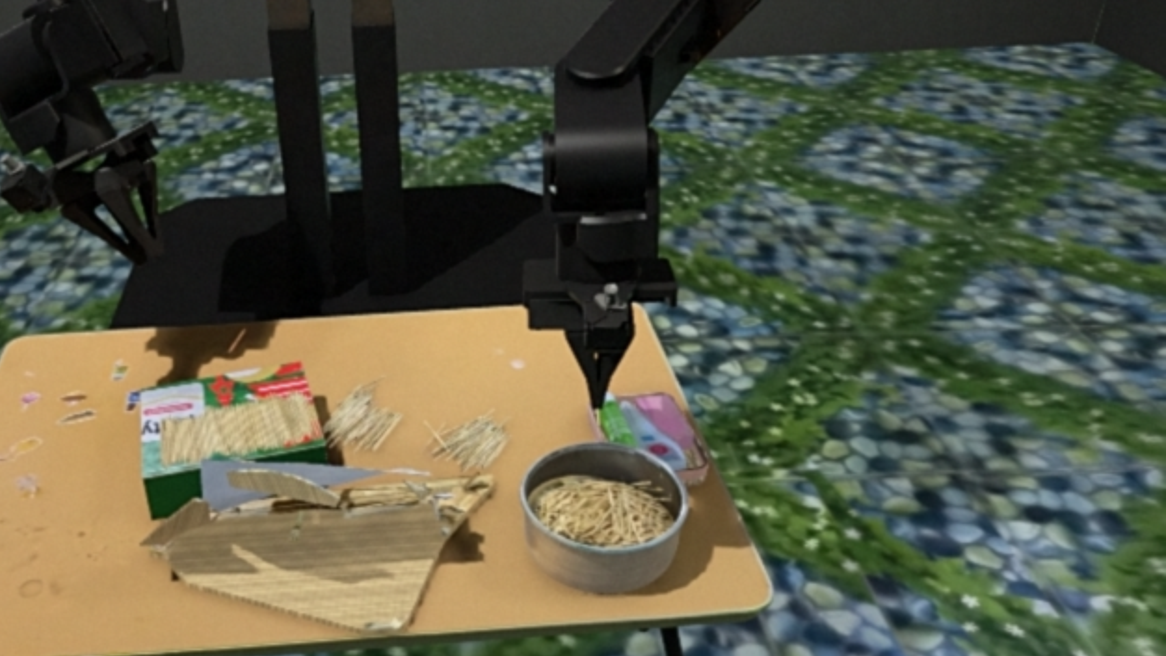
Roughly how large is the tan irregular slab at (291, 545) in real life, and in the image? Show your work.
True span ≈ 20.2 cm
Edges: (145, 538), (438, 553)
Span in the image = √((438 - 145)² + (553 - 538)²) = 293 px
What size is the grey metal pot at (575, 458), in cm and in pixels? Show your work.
True span ≈ 10.9 cm
Edges: (524, 517), (685, 517)
Span in the image = 685 - 524 = 161 px
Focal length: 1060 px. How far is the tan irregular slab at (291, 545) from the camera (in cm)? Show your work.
Distance from the camera = focal length × true span / span in the image = 1060 × 20.2 / 293 = 73.1 cm
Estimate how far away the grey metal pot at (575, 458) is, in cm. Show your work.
Distance from the camera = focal length × true span / span in the image = 1060 × 10.9 / 161 = 71.8 cm
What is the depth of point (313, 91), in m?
1.230
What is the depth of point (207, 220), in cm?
158.0
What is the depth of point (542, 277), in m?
0.723
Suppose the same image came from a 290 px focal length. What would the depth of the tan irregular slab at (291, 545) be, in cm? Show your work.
Distance from the camera = focal length × true span / span in the image = 290 × 20.2 / 293 = 20.0 cm
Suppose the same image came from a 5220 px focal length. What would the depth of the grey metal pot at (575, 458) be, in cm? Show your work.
Distance from the camera = focal length × true span / span in the image = 5220 × 10.9 / 161 = 353.4 cm
